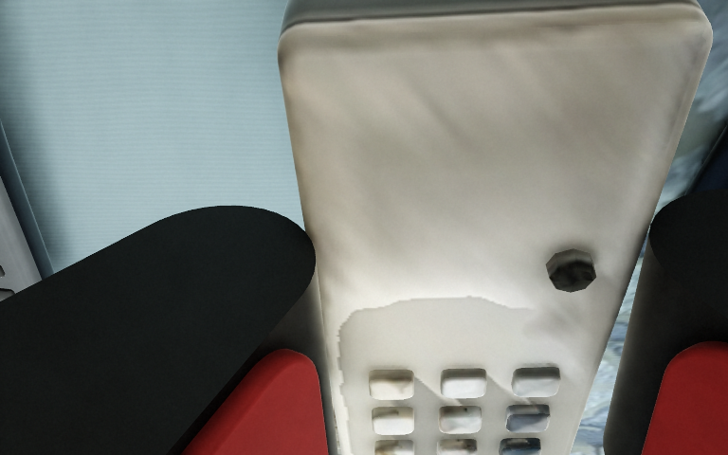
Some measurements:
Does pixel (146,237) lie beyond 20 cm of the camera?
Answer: no
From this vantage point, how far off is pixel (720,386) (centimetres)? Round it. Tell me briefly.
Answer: 8 cm or so.
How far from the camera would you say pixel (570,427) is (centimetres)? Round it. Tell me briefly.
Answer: Around 12 cm.
